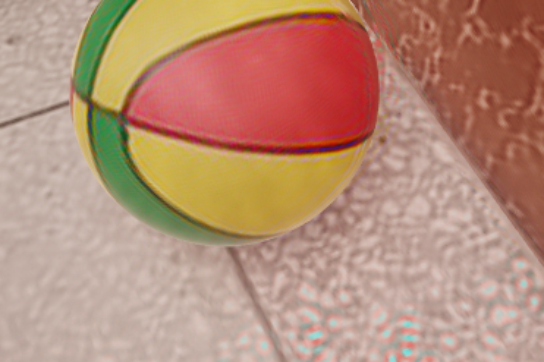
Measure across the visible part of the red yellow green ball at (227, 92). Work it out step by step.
Real span ≈ 19.0 cm
Opposite edges: (69, 92), (379, 92)
Span in the image = 379 - 69 = 310 px
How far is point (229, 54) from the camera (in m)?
0.456
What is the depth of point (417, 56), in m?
0.668
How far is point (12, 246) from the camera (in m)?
0.592
